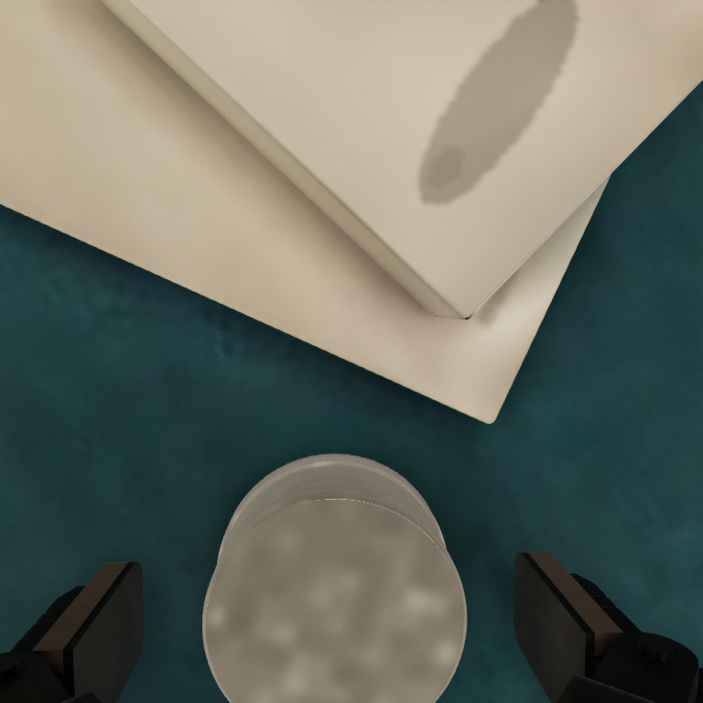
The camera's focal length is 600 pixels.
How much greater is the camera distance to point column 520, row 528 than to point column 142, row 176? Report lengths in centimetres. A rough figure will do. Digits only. 4
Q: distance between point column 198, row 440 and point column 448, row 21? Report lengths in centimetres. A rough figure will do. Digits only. 11
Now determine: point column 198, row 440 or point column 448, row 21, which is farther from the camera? point column 198, row 440
